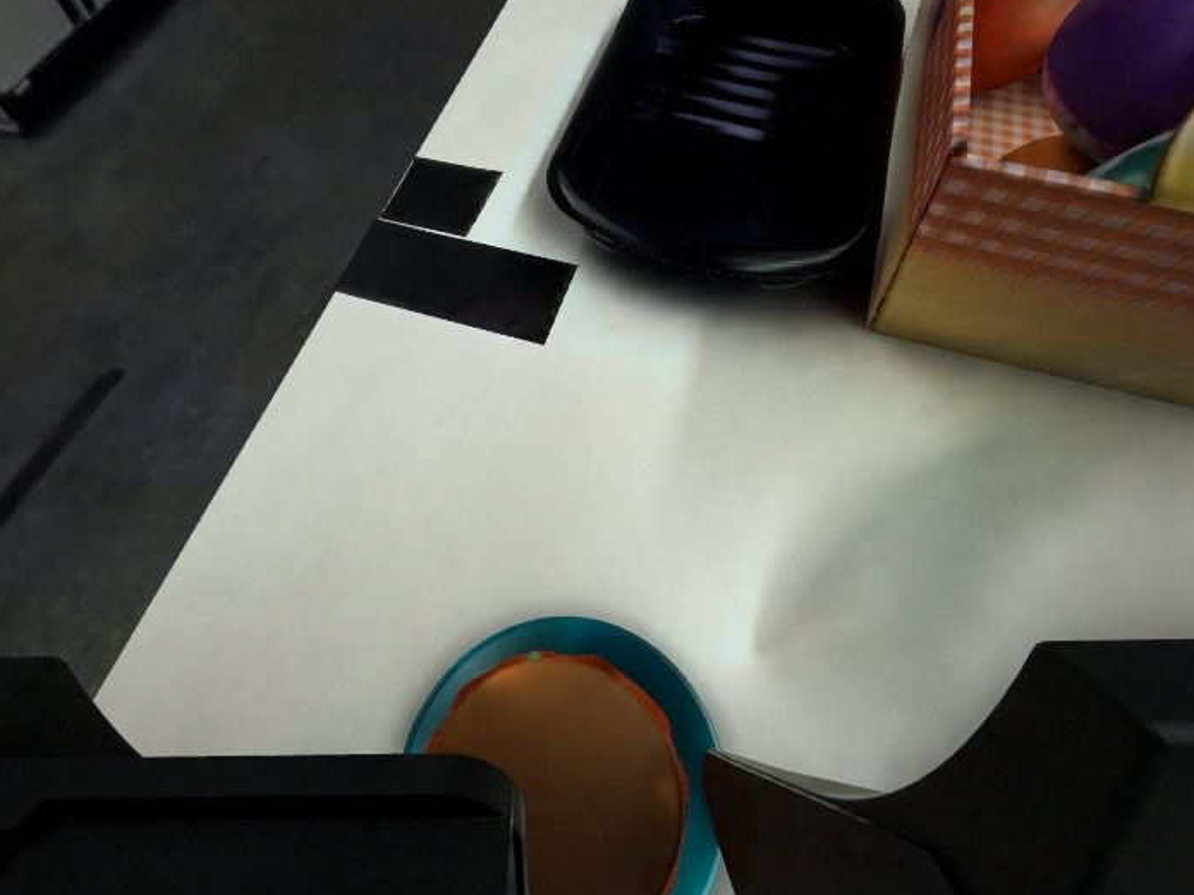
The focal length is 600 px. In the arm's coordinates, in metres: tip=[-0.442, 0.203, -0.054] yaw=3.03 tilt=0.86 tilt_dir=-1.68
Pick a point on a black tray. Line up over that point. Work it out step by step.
Black tray: at (770, 66)
Where the gripper would land: (553, 765)
Error right in the image: about 0.135 m
Error up in the image: about 0.363 m
Image right, in the arm's axes = (cos(yaw), sin(yaw)) = (cos(3.03), sin(3.03)) = (-0.994, 0.111)
Image up, in the arm's axes = (-sin(yaw), cos(yaw)) = (-0.111, -0.994)
Move = error right * image right + error up * image up = 0.135 * (-0.994, 0.111) + 0.363 * (-0.111, -0.994) = (-0.174, -0.346) m
Goal = tip + move = (-0.442, 0.203) + (-0.174, -0.346) = (-0.616, -0.143) m
Distance to move = sqrt((-0.174)^2 + (-0.346)^2) = 0.387 m
Lined up before the move (within 0.02 m)? 0.387 >= 0.02, so no
